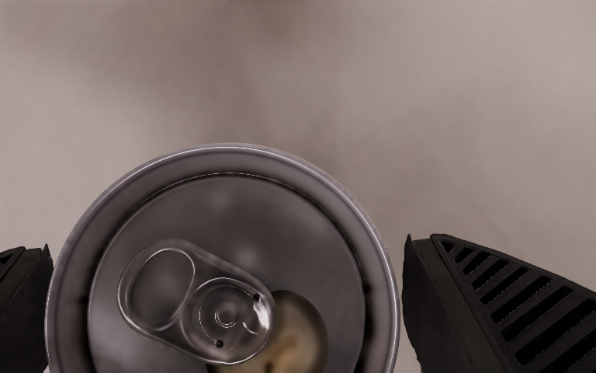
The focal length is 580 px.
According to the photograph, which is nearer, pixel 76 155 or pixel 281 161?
pixel 281 161

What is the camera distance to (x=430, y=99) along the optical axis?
0.835 feet

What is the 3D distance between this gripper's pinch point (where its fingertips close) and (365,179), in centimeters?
13.2

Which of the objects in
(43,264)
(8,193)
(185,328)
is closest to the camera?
(185,328)

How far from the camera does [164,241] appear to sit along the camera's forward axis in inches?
3.54

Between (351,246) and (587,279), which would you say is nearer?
(351,246)

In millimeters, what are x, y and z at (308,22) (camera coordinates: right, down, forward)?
(5, -72, 255)

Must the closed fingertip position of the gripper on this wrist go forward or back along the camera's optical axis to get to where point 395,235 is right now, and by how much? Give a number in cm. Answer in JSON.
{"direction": "forward", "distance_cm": 12.0}

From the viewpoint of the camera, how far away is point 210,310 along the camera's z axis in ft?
0.294

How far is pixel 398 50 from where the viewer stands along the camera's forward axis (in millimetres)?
256

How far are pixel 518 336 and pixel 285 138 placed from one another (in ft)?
0.555

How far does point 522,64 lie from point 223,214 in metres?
0.209

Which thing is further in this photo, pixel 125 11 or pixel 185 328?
pixel 125 11

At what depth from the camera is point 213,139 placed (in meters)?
0.247

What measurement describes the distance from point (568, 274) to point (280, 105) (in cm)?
14.3

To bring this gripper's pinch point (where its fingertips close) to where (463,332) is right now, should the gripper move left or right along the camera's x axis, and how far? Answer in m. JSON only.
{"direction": "right", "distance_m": 0.040}

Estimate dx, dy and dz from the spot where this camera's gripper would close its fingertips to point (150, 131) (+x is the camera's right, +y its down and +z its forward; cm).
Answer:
(-4.8, -4.4, 12.0)

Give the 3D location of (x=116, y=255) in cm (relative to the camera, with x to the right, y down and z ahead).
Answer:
(-2.9, 1.1, 9.1)

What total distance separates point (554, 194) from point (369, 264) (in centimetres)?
18.9

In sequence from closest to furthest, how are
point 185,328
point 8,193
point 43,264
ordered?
point 185,328 < point 43,264 < point 8,193

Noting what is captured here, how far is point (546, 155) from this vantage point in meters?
0.254

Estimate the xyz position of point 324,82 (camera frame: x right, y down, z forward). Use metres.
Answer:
(0.012, -0.045, 0.253)

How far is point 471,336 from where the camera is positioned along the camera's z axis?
0.091m

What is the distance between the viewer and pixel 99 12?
0.251 meters

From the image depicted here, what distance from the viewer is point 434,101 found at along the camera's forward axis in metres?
0.254

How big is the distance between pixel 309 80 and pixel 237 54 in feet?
0.110

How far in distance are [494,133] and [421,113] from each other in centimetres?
3.4
